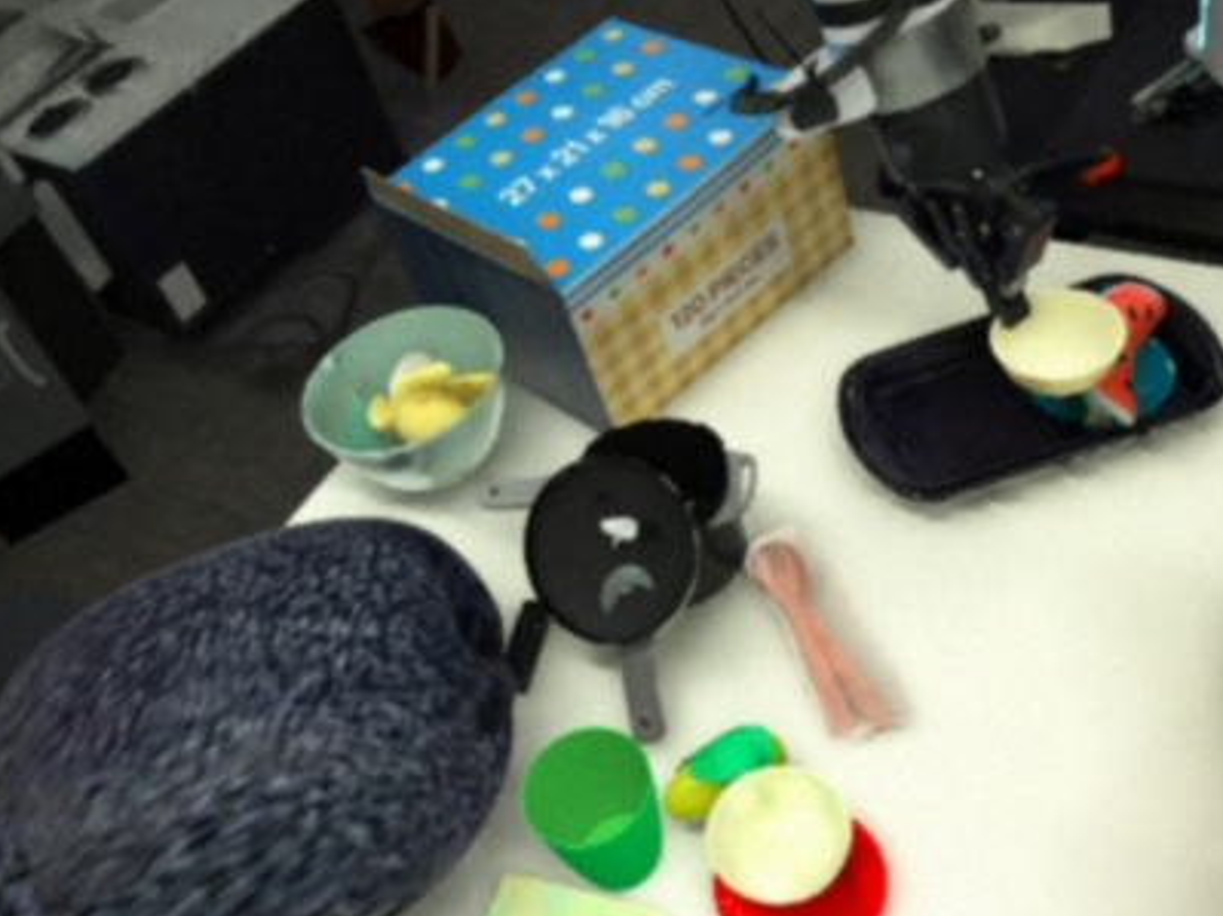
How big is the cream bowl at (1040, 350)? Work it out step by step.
True span ≈ 8.2 cm
Edges: (990, 341), (1124, 341)
Span in the image = 1124 − 990 = 134 px
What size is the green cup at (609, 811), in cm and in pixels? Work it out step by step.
True span ≈ 9.3 cm
Edges: (545, 747), (658, 860)
Span in the image = √((658 − 545)² + (860 − 747)²) = 160 px
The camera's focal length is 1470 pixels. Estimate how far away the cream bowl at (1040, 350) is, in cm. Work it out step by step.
Depth = focal length × true span ÷ span in the image = 1470 × 8.2 ÷ 134 = 90.0 cm
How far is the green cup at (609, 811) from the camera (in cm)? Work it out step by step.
Depth = focal length × true span ÷ span in the image = 1470 × 9.3 ÷ 160 = 85.4 cm
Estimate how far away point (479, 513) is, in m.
1.136
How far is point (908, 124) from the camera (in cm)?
87.9
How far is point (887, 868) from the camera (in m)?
0.835
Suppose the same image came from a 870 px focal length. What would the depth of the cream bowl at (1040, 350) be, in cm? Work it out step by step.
Depth = focal length × true span ÷ span in the image = 870 × 8.2 ÷ 134 = 53.2 cm
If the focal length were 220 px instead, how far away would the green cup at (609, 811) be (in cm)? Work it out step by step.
Depth = focal length × true span ÷ span in the image = 220 × 9.3 ÷ 160 = 12.8 cm
